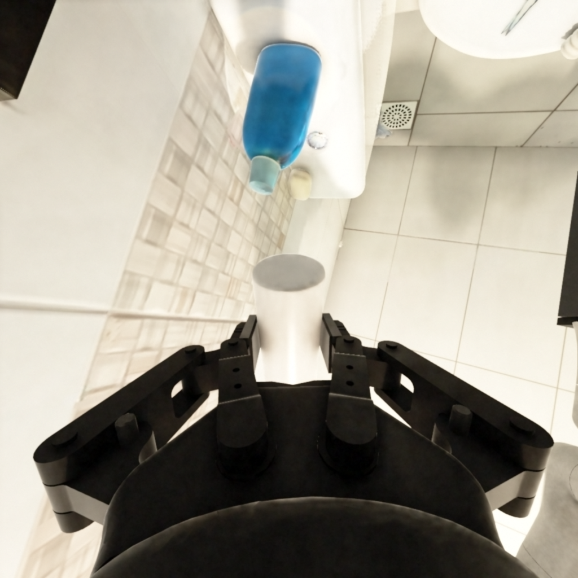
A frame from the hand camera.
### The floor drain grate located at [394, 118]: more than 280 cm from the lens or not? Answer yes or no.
no

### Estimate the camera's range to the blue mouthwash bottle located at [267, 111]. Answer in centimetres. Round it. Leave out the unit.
24

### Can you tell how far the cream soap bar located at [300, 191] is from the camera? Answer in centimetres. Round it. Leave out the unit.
48

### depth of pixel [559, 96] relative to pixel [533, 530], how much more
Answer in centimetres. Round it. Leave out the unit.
37

